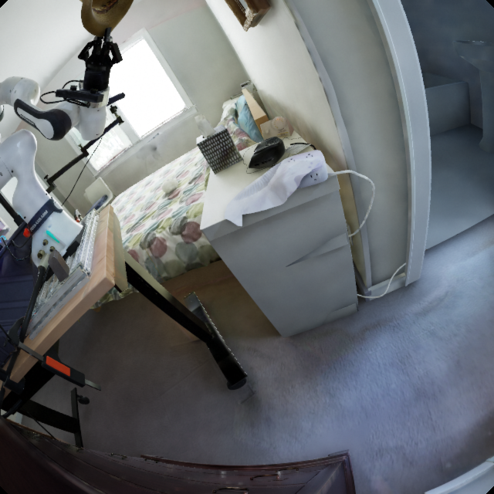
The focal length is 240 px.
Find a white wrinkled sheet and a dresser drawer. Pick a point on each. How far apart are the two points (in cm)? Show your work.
White wrinkled sheet: at (258, 190), depth: about 57.2 cm
Dresser drawer: at (268, 482), depth: about 32.6 cm
Offset in the image plane: about 64.1 cm
Depth offset = 57.2 - 32.6 = 24.6 cm
Straight-line distance = sqrt(offset in the image plane^2 + depth offset^2) = sqrt(64.1^2 + 24.6^2) = 68.7 cm
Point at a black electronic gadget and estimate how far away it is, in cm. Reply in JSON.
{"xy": [265, 151], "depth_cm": 63.8}
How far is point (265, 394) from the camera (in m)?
0.85
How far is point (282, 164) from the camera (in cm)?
53.8
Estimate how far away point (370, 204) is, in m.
0.54
